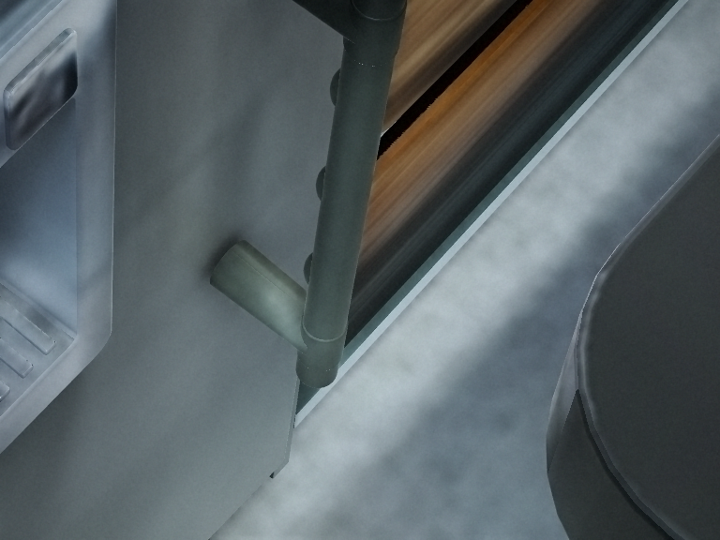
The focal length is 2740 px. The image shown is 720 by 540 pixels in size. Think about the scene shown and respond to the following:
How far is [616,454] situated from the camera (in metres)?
0.258

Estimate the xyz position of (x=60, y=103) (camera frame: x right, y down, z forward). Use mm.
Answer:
(-63, -35, 578)

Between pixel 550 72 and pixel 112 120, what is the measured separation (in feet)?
1.354

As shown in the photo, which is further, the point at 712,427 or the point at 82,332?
the point at 82,332

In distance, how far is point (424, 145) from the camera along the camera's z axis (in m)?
0.928

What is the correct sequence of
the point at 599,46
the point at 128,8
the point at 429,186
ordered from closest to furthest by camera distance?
the point at 128,8 < the point at 429,186 < the point at 599,46

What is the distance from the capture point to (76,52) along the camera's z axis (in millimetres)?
568

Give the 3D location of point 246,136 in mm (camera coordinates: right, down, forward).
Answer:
(-31, -36, 738)

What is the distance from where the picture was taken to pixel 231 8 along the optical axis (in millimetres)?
668

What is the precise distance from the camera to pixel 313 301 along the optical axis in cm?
75.3

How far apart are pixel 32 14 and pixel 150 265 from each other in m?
0.199

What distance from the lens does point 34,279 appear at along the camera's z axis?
680 mm

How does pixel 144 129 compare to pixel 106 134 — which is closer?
pixel 106 134

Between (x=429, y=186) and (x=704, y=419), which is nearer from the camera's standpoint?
(x=704, y=419)

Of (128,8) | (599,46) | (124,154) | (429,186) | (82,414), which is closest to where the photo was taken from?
(128,8)

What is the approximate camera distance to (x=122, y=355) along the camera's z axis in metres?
0.773

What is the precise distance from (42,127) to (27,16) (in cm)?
6.6

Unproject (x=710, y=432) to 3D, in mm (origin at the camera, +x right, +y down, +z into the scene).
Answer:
(33, 15, 260)

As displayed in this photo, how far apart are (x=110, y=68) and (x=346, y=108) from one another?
85mm

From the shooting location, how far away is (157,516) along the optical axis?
91.3cm

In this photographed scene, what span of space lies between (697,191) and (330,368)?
0.517m

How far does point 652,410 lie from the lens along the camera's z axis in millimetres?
260

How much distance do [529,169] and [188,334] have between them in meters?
0.285
